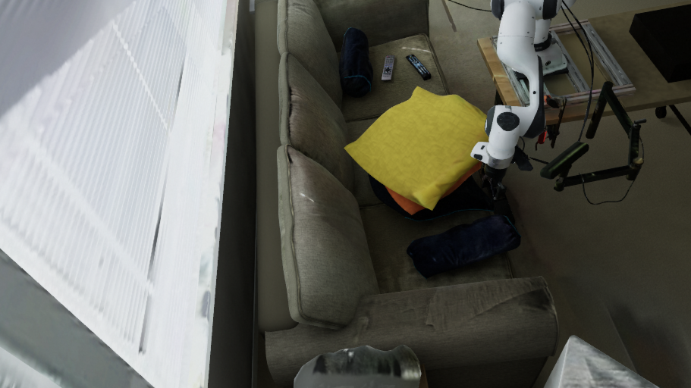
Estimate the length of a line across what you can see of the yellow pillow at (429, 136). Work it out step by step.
Actual size: about 44.0 cm
Edge pixels: (383, 184), (464, 100)
Apparent size = sqrt((464 - 383)^2 + (184 - 100)^2) = 117 px
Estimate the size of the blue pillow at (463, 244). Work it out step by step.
Actual size: about 39.6 cm
Edge pixels: (413, 262), (515, 227)
Apparent size = sqrt((515 - 413)^2 + (262 - 227)^2) = 108 px
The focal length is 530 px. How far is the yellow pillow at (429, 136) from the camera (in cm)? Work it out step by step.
Distance = focal length * actual size / apparent size = 530 * 44.0 / 117 = 199.3 cm
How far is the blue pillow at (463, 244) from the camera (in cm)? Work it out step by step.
Distance = focal length * actual size / apparent size = 530 * 39.6 / 108 = 194.3 cm
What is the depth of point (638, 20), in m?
2.257
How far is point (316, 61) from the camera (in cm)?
252.2
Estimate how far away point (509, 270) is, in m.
2.062
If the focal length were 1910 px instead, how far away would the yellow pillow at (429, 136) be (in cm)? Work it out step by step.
Distance = focal length * actual size / apparent size = 1910 * 44.0 / 117 = 718.3 cm
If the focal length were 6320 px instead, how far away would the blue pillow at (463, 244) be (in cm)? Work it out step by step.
Distance = focal length * actual size / apparent size = 6320 * 39.6 / 108 = 2317.3 cm
